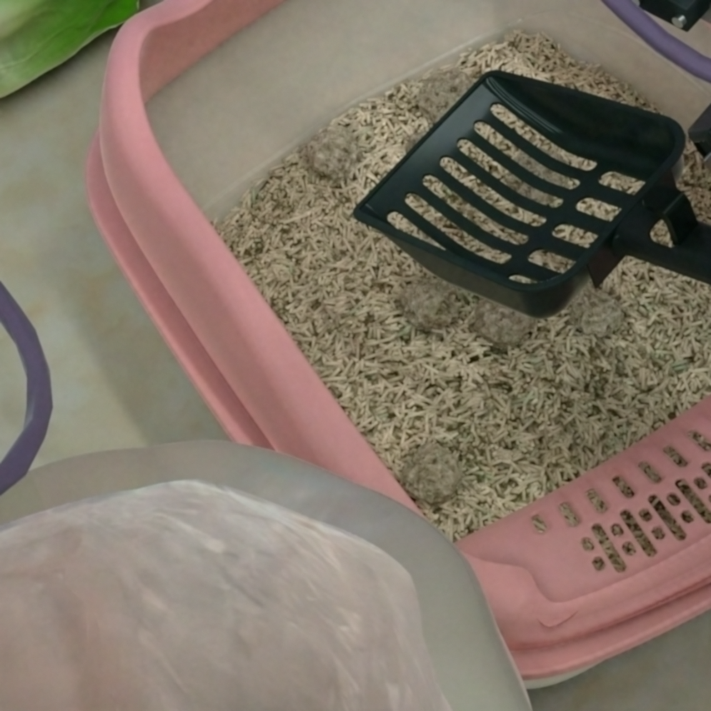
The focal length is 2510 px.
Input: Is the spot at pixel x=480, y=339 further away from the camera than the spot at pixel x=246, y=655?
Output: yep
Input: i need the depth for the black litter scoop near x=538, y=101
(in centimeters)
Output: approximately 105.6 cm
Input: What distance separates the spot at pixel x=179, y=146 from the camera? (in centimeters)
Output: approximately 116.2 cm
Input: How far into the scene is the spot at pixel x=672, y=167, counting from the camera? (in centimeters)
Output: approximately 99.4 cm
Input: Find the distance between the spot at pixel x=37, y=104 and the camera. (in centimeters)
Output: approximately 125.7 cm
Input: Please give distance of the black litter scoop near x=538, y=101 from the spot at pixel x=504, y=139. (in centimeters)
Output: approximately 12.0 cm
